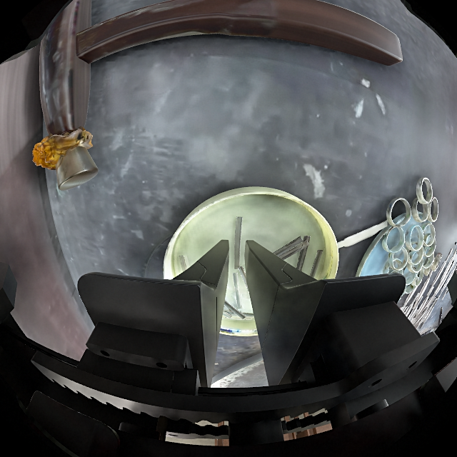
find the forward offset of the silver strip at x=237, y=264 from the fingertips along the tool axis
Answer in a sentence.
Along the gripper's pointing direction, the silver strip at x=237, y=264 lies ahead of the fingertips by 0.3 in.

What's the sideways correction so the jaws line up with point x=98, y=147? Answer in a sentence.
The sideways correction needed to align the end effector with point x=98, y=147 is 3.2 in to the left.

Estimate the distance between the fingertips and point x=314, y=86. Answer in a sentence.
The Euclidean distance from the gripper fingertips to point x=314, y=86 is 4.0 in.

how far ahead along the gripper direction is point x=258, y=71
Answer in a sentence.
For the fingertips to be even with point x=258, y=71, the arm must advance 0.4 in.

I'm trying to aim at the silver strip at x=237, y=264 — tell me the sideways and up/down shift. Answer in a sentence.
The in-plane displacement between the gripper axis and the silver strip at x=237, y=264 amounts to 0.1 in to the right and 0.6 in down.

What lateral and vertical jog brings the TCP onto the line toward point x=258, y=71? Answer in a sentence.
Lining up the fingers on point x=258, y=71 means moving them 0.4 in to the right and 3.8 in up.

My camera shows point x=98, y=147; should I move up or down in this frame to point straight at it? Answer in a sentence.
In the camera picture, the jaws need to travel toward point x=98, y=147 by going up.

